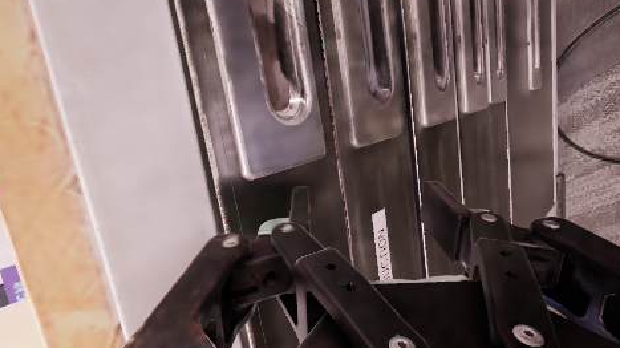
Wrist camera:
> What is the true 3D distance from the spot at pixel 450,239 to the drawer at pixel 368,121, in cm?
9.0 cm
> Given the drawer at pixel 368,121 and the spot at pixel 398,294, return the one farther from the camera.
the drawer at pixel 368,121
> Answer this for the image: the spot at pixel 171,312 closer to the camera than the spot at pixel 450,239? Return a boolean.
true
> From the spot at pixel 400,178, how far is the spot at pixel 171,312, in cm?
18.0 cm
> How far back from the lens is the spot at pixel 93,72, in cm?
10.5 cm
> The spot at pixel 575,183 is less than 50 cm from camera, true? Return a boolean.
false
